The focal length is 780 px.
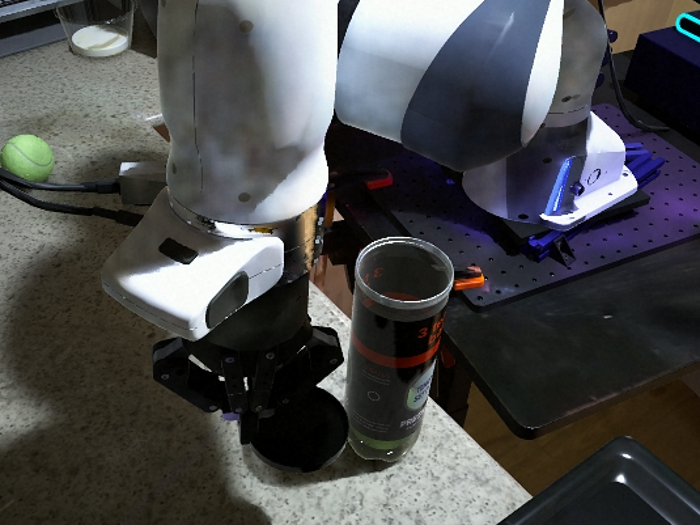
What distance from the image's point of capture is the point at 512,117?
387mm

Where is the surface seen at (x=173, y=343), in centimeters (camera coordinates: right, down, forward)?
(-11.4, 5.3, 49.7)

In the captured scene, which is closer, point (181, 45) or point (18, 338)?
point (181, 45)

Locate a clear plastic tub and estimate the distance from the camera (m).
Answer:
[96,28], 1.215 m

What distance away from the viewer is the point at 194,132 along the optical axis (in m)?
0.360

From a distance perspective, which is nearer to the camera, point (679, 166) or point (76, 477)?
point (76, 477)

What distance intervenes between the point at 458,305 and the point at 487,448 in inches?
38.92

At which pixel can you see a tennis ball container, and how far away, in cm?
(391,424), 66.8 cm

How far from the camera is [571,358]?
842 mm

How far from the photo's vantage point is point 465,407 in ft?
4.030

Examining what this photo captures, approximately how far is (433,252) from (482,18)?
0.269m

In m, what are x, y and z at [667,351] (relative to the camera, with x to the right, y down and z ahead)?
(0.342, 0.096, 0.858)

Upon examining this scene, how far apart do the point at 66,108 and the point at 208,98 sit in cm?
89.3

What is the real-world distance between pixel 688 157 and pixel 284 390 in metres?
0.837

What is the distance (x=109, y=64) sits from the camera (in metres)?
1.253

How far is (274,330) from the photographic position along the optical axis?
0.453 metres

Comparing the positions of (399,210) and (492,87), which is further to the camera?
(399,210)

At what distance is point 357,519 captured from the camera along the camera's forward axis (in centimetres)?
67.4

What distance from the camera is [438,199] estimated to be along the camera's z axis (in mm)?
1027
